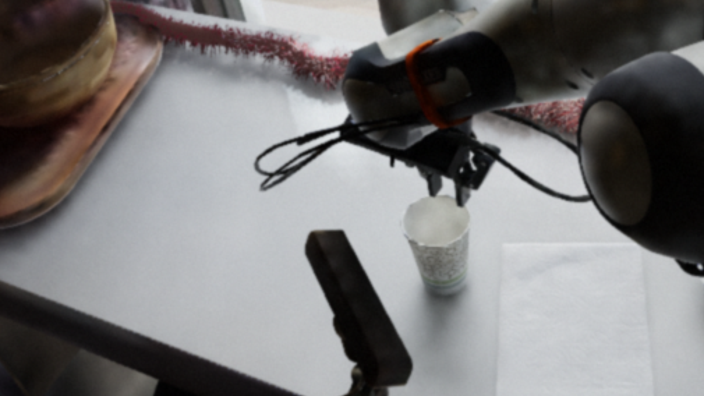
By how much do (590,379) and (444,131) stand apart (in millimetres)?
380

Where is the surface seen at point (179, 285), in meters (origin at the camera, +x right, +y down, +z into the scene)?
(-0.245, 0.123, 1.362)

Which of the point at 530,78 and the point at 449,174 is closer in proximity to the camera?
the point at 530,78

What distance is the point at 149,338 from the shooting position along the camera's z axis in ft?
4.285

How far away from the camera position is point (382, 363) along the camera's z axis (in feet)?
2.486

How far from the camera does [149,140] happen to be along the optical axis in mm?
1595

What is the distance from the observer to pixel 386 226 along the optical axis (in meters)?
1.371

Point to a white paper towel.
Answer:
[588, 328]

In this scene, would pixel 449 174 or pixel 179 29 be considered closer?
pixel 449 174

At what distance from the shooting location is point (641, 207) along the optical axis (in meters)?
0.497

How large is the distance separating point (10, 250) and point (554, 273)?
815 millimetres

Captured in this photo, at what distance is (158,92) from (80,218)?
29.8 cm

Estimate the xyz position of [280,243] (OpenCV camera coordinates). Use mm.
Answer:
(-102, 65, 1384)

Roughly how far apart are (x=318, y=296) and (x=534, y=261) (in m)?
0.291

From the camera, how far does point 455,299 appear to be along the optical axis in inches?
49.71

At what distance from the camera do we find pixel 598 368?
1153 millimetres

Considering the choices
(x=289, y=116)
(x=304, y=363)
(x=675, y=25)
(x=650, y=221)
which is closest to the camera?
(x=650, y=221)

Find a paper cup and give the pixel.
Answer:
(445, 262)

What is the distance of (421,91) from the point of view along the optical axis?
29.90 inches
